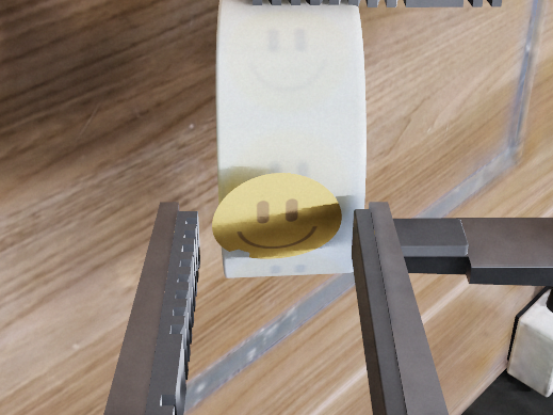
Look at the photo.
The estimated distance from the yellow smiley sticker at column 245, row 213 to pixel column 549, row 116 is 56 cm.
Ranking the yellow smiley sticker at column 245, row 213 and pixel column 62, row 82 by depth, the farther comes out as pixel column 62, row 82.
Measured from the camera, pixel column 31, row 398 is 37 cm away.
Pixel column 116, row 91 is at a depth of 33 cm.
